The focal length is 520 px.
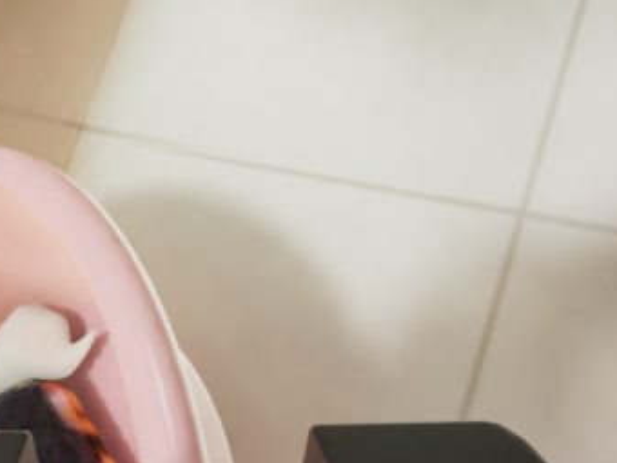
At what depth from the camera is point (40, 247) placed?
224mm

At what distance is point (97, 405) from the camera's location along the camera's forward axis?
0.270m

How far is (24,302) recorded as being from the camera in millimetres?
274

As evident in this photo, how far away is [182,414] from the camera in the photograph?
121mm

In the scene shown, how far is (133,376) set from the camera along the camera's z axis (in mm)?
125

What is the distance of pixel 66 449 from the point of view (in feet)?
0.749

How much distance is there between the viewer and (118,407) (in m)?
0.264

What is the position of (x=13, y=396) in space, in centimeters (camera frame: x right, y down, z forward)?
(-15.6, 8.8, 24.4)

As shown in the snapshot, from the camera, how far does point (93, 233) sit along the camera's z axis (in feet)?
0.472

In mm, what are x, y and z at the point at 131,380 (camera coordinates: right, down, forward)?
(-46, 38, 126)

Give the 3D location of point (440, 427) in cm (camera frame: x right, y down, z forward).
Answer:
(1.1, 1.8, 5.3)

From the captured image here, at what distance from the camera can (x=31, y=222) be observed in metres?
0.196
